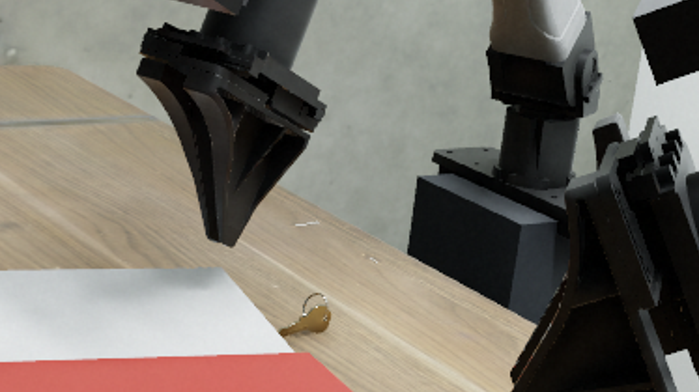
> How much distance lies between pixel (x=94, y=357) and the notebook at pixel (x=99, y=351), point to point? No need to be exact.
About 1 cm apart.
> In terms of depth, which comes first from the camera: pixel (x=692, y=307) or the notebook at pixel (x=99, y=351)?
It's pixel (x=692, y=307).
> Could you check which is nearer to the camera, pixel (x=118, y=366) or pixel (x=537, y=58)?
Pixel (x=118, y=366) is the nearer one.
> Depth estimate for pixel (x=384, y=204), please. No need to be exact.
About 202 cm.
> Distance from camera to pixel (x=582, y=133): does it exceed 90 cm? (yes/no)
Yes
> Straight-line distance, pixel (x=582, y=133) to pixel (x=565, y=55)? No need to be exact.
Just about 82 cm.
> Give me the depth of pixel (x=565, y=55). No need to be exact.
It's roughly 135 cm from the lens.
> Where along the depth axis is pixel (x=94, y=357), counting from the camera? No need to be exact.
Roughly 88 cm.
